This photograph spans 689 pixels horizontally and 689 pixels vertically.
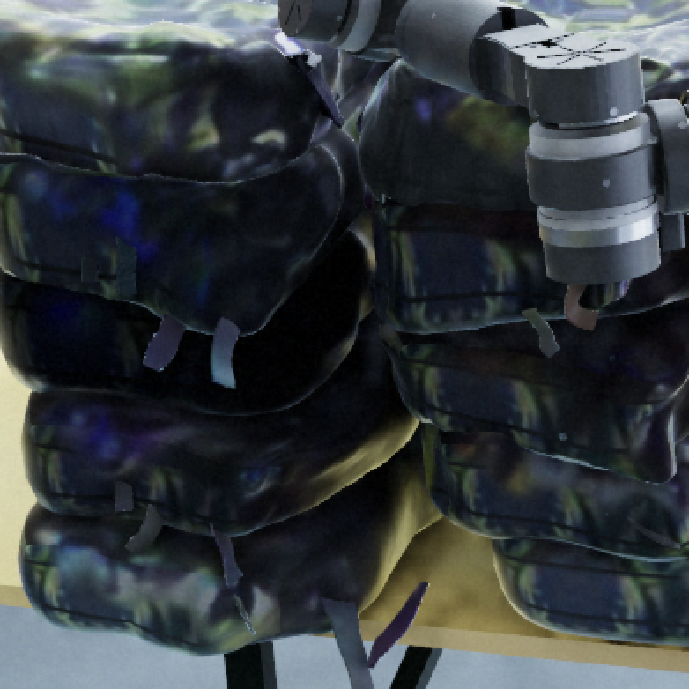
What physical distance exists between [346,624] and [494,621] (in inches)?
5.72

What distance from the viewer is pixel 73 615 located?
4292mm

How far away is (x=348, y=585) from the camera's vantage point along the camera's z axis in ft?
14.07

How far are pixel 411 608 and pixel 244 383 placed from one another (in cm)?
28.6

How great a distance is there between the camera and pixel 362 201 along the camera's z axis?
4202 millimetres

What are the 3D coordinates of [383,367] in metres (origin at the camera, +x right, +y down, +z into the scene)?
(0.037, 0.022, 4.269)

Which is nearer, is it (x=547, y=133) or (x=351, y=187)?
(x=547, y=133)

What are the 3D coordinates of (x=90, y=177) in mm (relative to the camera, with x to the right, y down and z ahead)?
(-236, -156, 4109)

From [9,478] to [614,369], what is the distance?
31.19 inches

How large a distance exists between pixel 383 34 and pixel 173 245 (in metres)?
0.36

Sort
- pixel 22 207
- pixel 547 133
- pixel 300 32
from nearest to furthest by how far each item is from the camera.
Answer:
1. pixel 547 133
2. pixel 300 32
3. pixel 22 207

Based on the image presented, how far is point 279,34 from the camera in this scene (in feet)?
13.52

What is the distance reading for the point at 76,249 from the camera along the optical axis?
4.13 m

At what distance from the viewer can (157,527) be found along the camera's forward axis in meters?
4.26

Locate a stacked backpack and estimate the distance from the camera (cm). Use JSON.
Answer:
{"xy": [90, 228], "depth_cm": 411.7}

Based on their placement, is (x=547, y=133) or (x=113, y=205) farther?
(x=113, y=205)

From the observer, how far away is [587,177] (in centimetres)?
353.0

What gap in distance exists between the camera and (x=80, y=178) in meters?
4.11
